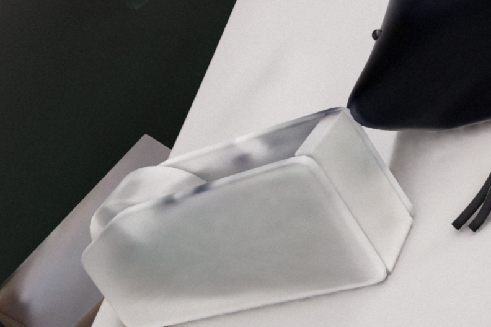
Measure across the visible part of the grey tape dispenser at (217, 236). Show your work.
Real span: about 24.9 cm
Edges: (89, 276), (397, 182)
Span in the image = sqrt((397 - 89)^2 + (276 - 182)^2) = 322 px
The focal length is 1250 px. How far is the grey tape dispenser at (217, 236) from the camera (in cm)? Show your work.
Depth = focal length * real span / span in the image = 1250 * 24.9 / 322 = 96.7 cm
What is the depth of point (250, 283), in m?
0.905
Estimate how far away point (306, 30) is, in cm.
118.9
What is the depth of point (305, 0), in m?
1.237
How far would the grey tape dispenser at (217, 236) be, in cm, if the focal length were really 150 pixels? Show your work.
Depth = focal length * real span / span in the image = 150 * 24.9 / 322 = 11.6 cm
